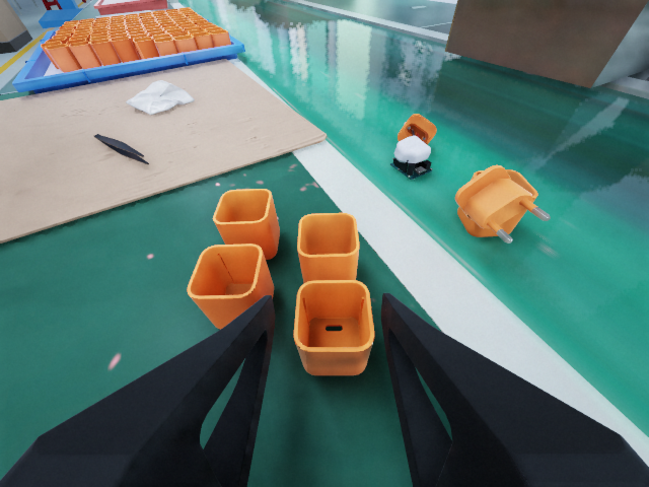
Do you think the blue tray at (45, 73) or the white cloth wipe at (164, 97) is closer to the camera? the white cloth wipe
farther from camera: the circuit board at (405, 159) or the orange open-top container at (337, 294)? the circuit board
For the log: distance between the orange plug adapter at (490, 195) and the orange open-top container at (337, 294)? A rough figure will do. 4 inches
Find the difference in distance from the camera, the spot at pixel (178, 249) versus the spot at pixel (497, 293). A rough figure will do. 1 inch
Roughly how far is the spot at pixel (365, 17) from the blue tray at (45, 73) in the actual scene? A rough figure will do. 30 inches
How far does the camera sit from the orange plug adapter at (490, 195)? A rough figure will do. 6 inches
